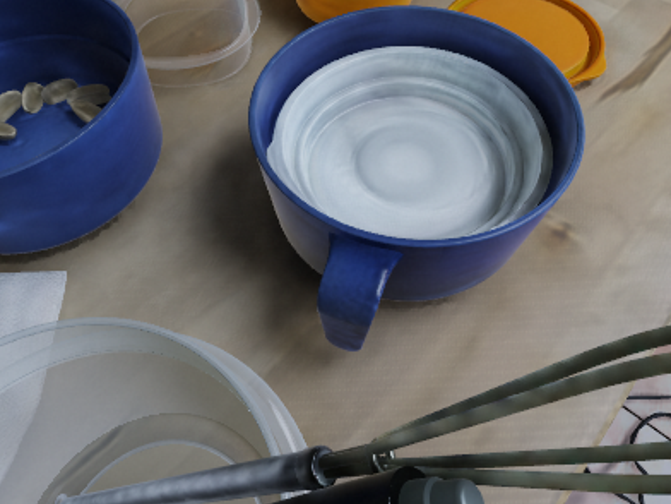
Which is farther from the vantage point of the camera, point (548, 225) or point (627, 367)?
point (548, 225)

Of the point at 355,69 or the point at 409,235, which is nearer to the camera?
the point at 409,235

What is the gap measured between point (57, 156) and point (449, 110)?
0.144m

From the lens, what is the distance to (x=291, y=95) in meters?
0.184

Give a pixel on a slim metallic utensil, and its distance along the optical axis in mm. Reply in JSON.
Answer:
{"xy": [319, 465], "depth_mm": 77}

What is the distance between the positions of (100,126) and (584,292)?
0.177 metres

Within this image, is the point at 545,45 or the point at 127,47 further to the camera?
the point at 545,45

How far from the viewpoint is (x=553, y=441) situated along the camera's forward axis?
15.8 centimetres

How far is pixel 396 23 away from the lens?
0.633 ft

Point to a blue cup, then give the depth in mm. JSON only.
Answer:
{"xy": [401, 271], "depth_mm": 151}

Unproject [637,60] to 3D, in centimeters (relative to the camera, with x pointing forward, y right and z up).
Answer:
(24.7, 14.8, 9.4)

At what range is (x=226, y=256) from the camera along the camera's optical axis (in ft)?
0.631

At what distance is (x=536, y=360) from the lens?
0.171 m

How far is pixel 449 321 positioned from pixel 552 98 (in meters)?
0.085

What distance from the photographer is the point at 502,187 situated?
0.183 metres

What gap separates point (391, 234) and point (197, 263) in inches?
2.92

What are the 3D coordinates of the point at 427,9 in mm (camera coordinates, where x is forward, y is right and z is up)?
(188, 34, 91)

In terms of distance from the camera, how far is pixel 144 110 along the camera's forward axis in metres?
0.186

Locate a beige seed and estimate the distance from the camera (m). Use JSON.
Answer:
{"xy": [48, 96], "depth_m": 0.228}

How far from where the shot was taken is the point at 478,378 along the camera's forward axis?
16.8 cm
